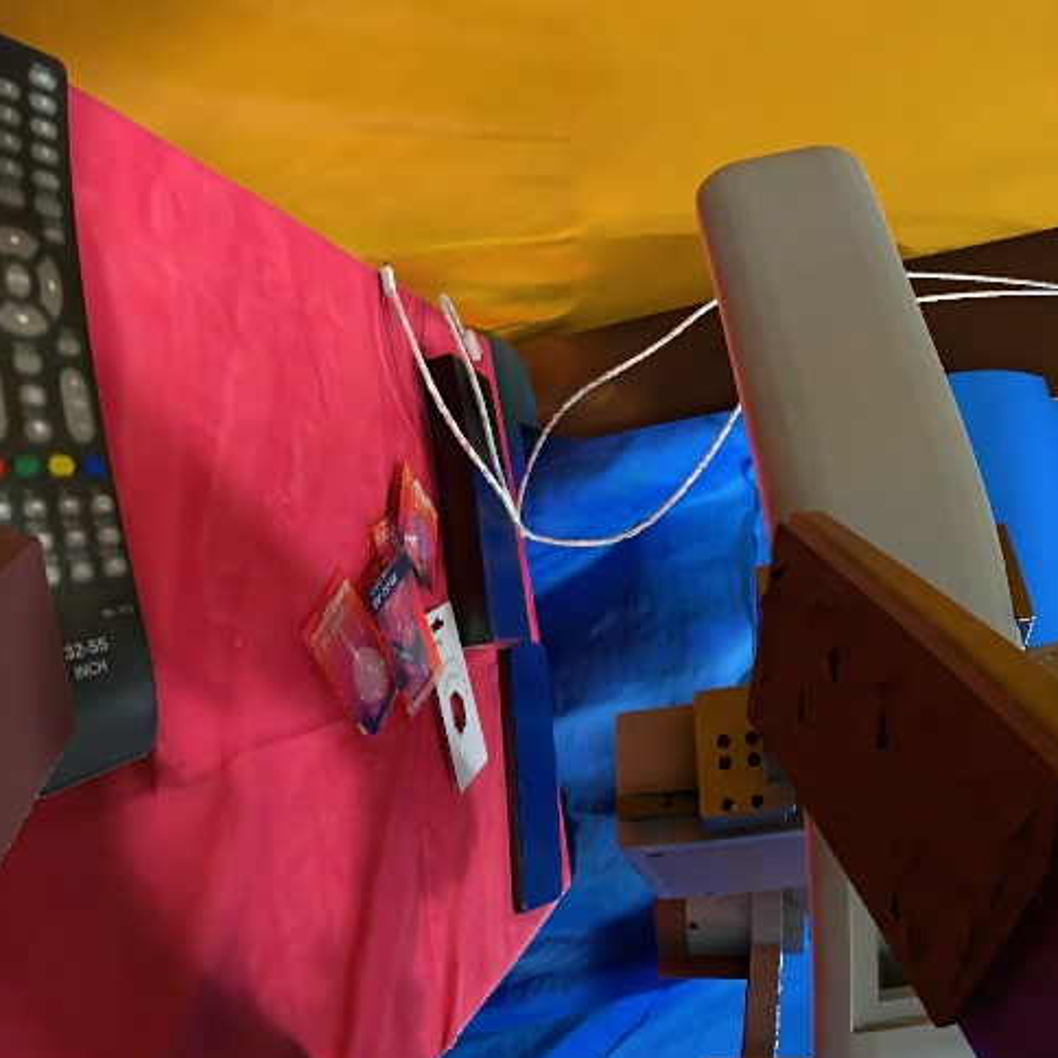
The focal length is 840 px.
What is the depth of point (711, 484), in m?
0.582
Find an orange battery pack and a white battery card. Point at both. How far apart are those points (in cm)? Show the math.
Orange battery pack: pixel (401, 600), depth ≈ 38.1 cm
White battery card: pixel (449, 650), depth ≈ 43.3 cm
Gap across the image ≈ 3.7 cm
Depth gap = 43.3 - 38.1 = 5.2 cm
Straight-line distance = √(gap across the image² + depth gap²) = √(3.7² + 5.2²) = 6.4 cm
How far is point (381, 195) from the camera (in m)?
0.413
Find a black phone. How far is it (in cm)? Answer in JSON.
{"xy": [525, 713], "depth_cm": 50.9}
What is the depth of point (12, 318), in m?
0.189
